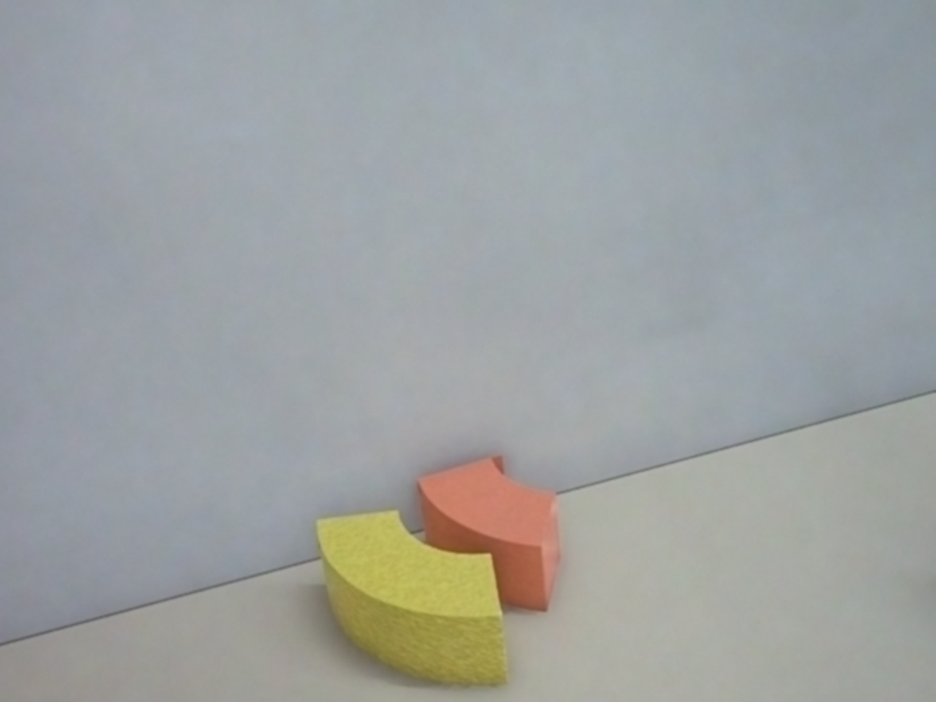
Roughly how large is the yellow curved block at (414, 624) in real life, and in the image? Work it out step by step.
True span ≈ 8.4 cm
Edge pixels: (403, 527), (420, 677)
Span in the image = √((420 - 403)² + (677 - 527)²) = 151 px
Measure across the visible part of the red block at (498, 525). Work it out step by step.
True span ≈ 9.3 cm
Edge pixels: (435, 474), (556, 571)
Span in the image = √((556 - 435)² + (571 - 474)²) = 155 px
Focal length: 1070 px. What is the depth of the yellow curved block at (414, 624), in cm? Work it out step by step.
Distance = focal length · true span / span in the image = 1070 · 8.4 / 151 = 59.5 cm
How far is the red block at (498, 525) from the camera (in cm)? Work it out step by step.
Distance = focal length · true span / span in the image = 1070 · 9.3 / 155 = 64.2 cm
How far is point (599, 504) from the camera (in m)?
0.694
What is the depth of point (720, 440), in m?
0.731
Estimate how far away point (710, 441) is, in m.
0.729
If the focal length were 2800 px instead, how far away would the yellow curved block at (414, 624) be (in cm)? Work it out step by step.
Distance = focal length · true span / span in the image = 2800 · 8.4 / 151 = 155.8 cm
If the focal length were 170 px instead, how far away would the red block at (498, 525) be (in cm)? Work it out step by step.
Distance = focal length · true span / span in the image = 170 · 9.3 / 155 = 10.2 cm
